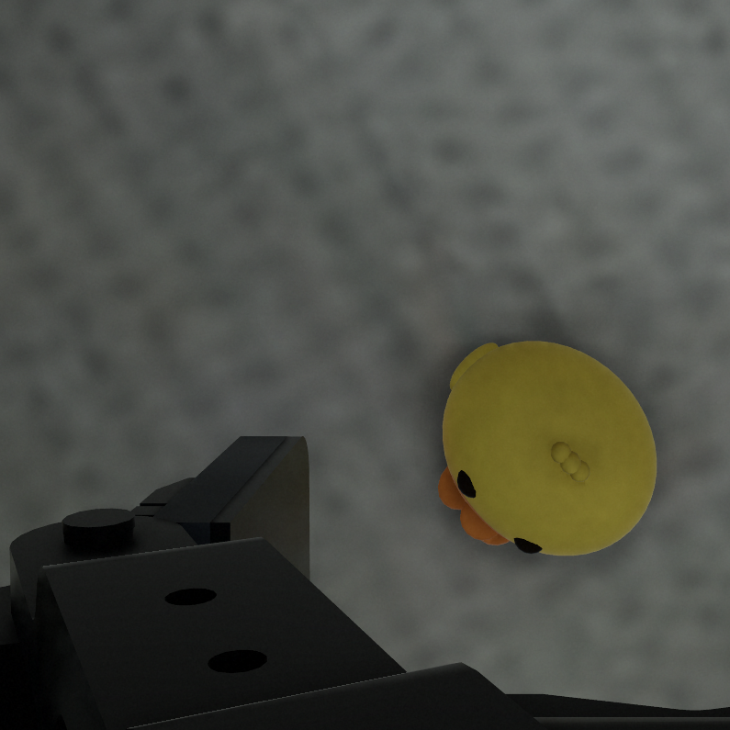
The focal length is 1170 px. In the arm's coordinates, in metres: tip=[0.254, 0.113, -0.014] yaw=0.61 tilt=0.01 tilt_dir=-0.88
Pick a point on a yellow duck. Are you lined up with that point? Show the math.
Yellow duck: at (520, 432)
Going straight down, the gripper lands at: (571, 467)
Error right in the image ≈ -0.007 m
Error up in the image ≈ 0.005 m
Image right, in the arm's axes = (cos(yaw), sin(yaw)) = (cos(0.61), sin(0.61)) = (0.820, 0.573)
Image up, in the arm's axes = (-sin(yaw), cos(yaw)) = (-0.573, 0.820)
Move = error right × image right + error up × image up = -0.007 × (0.820, 0.573) + 0.005 × (-0.573, 0.820) = (-0.009, 0.000) m
New position = tip + move = (0.254, 0.113) + (-0.009, 0.000) = (0.245, 0.113) m
Distance to move = √((-0.009)² + 0.000²) = 0.009 m
Lined up (within 0.02 m)? 0.009 < 0.02, so yes
